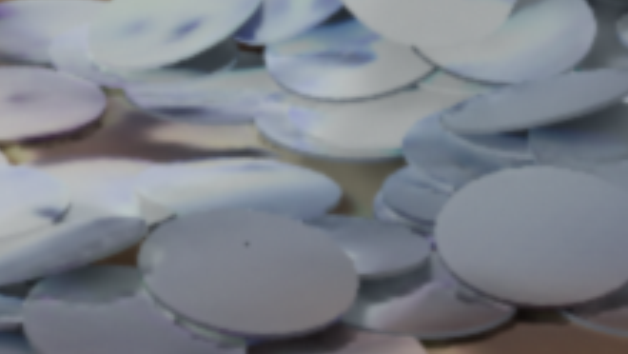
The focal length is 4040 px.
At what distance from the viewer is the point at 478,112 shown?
105.4cm

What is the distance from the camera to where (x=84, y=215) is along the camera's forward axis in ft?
3.397

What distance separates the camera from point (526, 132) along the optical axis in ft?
3.464

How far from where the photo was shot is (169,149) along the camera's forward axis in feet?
3.547

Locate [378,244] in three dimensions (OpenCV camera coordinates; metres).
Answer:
(0.016, 0.017, 1.009)

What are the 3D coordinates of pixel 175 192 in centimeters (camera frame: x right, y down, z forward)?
(-3.6, 0.4, 103.8)

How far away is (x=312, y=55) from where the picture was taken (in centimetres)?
110.8

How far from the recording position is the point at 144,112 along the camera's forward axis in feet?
3.626

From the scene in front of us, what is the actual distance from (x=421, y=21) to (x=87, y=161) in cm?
10.0

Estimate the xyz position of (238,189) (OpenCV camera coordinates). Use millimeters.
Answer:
(-20, 3, 1043)

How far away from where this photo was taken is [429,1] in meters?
1.099

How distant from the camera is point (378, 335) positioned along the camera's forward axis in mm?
968

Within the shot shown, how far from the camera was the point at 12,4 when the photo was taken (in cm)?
117.9
